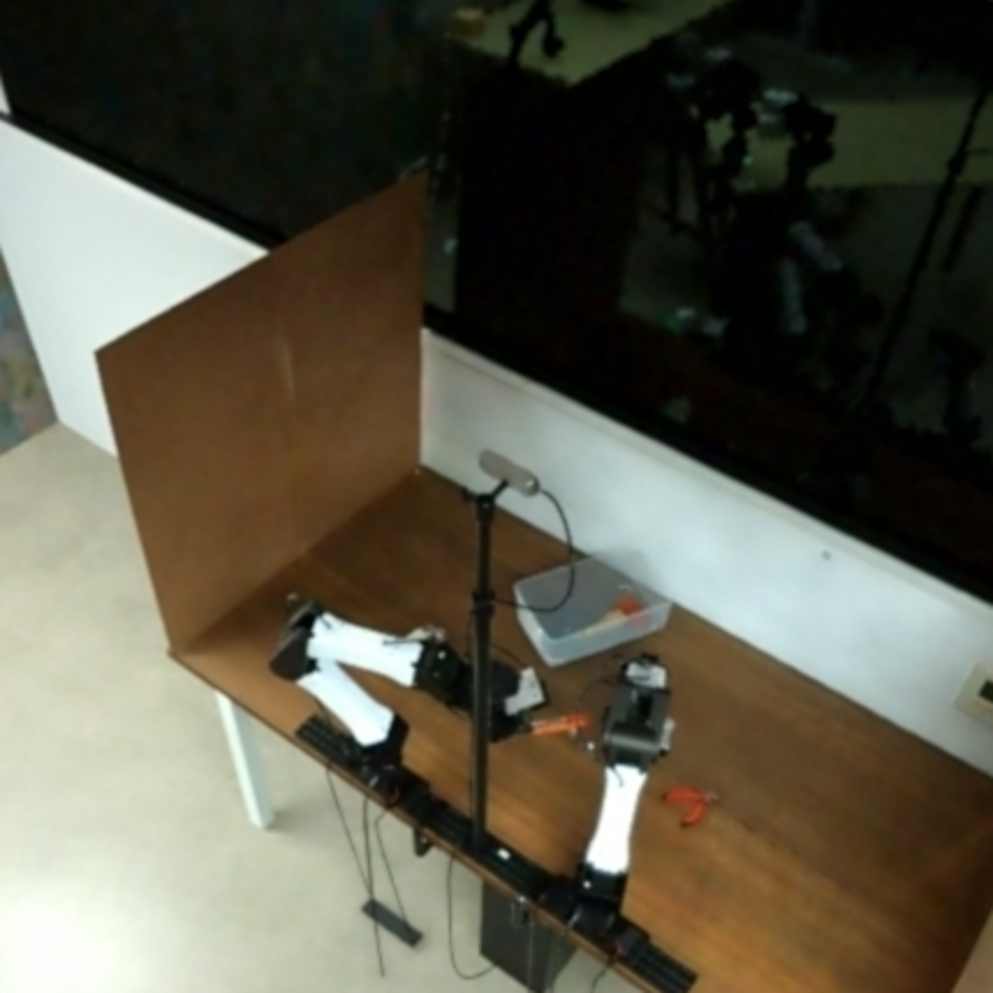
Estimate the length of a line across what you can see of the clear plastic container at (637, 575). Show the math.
Actual size ≈ 32.7 cm
Opposite edges: (525, 629), (666, 578)
Size in the image = √((666 - 525)² + (629 - 578)²) = 150 px
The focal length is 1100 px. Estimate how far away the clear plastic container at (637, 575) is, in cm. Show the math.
Distance from the camera = focal length × actual size / size in the image = 1100 × 32.7 / 150 = 239.8 cm
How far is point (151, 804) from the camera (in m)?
2.917
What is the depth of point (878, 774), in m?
2.193
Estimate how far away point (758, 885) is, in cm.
201.9
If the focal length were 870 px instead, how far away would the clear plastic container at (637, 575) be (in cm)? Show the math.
Distance from the camera = focal length × actual size / size in the image = 870 × 32.7 / 150 = 189.7 cm
